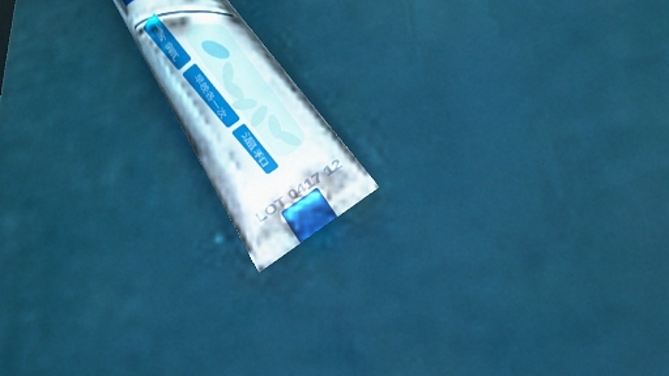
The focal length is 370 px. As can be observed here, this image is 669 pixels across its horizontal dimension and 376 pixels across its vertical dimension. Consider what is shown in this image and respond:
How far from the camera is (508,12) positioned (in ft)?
0.510

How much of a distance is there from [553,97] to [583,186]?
36mm

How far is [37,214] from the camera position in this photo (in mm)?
172

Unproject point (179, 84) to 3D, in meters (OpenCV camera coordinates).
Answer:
(-0.063, -0.042, 0.151)

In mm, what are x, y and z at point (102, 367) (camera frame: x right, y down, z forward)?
(-93, 72, 150)

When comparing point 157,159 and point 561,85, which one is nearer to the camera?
point 561,85

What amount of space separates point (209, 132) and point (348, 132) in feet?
0.184

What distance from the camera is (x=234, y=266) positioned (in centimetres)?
15.0

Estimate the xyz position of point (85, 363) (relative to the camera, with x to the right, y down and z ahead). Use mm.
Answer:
(-101, 72, 152)

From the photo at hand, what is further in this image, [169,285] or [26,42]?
[26,42]

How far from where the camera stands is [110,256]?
0.161 meters

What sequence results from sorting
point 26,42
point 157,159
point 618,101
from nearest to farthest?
point 618,101
point 157,159
point 26,42

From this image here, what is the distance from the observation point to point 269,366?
0.457 feet

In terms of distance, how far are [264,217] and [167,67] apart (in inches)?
2.88

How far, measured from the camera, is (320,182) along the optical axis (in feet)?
0.486

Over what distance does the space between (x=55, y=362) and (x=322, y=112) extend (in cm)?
15.2

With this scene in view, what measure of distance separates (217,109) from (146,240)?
6.5 cm

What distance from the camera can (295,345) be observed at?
13.9 centimetres

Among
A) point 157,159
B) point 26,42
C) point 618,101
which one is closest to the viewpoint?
point 618,101

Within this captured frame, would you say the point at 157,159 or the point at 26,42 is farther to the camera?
the point at 26,42

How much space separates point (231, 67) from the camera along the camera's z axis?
150 millimetres

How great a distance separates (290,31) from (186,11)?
0.147 ft

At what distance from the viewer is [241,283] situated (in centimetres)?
14.8
